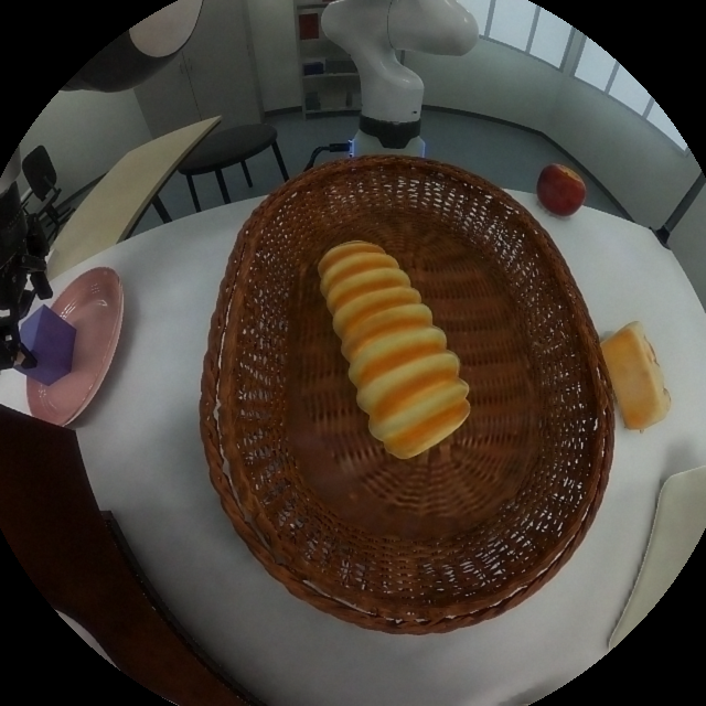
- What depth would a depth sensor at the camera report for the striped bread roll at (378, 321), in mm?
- around 154 mm
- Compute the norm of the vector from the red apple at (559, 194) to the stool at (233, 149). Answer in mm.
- around 1270 mm
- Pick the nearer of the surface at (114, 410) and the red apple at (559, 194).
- the surface at (114, 410)
